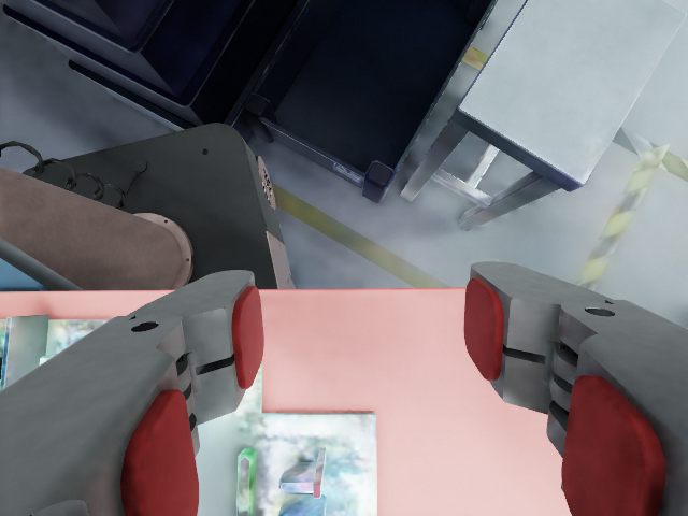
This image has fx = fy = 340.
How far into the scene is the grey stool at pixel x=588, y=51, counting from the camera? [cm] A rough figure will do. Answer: 52
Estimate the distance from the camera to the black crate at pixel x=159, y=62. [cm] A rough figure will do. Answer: 56
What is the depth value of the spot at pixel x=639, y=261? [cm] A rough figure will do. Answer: 90
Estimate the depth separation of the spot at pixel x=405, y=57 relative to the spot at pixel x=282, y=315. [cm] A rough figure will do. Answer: 77
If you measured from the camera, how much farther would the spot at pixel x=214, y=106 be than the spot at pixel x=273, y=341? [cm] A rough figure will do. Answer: 55
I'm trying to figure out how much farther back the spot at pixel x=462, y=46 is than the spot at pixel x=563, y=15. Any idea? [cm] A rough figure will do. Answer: 44
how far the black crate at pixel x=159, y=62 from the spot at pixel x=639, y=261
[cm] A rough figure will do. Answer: 119
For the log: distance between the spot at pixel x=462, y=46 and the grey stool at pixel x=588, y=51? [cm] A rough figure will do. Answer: 53
